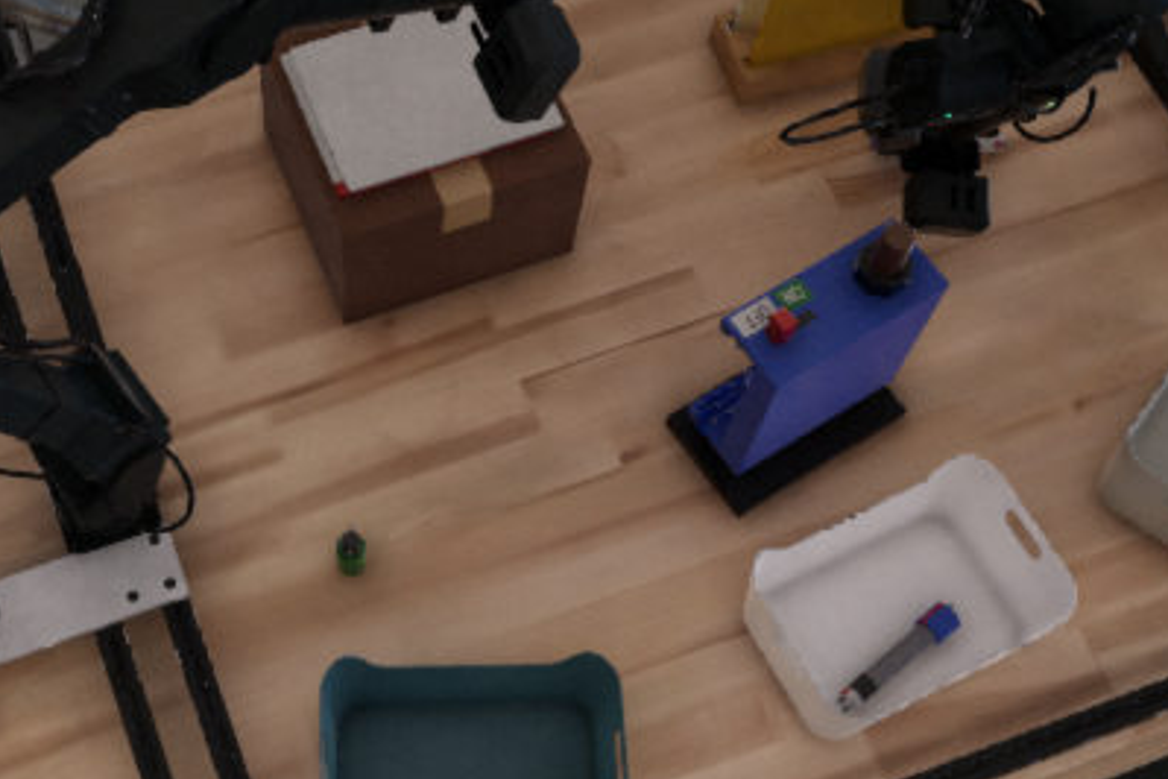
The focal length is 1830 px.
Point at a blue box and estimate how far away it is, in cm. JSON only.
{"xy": [777, 417], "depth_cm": 121.3}
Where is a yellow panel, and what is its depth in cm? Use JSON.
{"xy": [815, 16], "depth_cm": 137.8}
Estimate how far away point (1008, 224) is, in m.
1.404
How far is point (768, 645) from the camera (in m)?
1.235
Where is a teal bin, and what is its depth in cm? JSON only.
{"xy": [522, 759], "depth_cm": 123.5}
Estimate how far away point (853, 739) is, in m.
1.243
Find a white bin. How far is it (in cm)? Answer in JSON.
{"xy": [882, 575], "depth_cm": 128.8}
